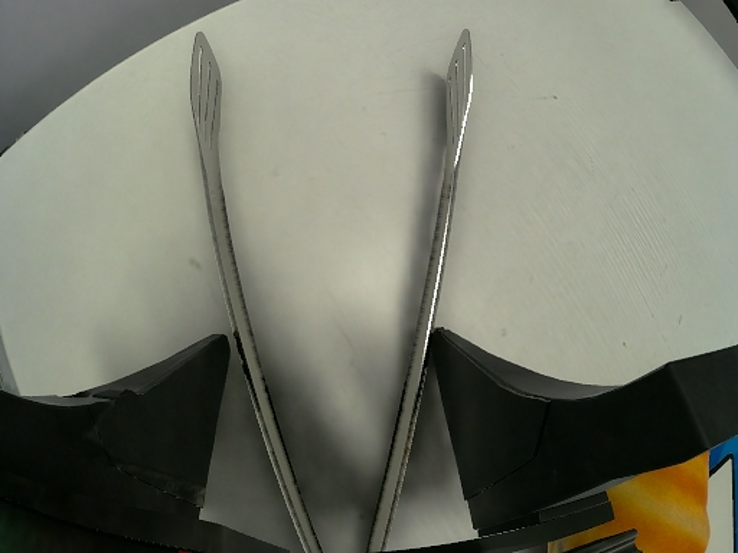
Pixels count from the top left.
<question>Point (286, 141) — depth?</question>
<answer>17.6 centimetres.</answer>
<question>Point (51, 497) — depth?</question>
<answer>2.3 centimetres.</answer>
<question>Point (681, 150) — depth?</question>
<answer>20.1 centimetres.</answer>
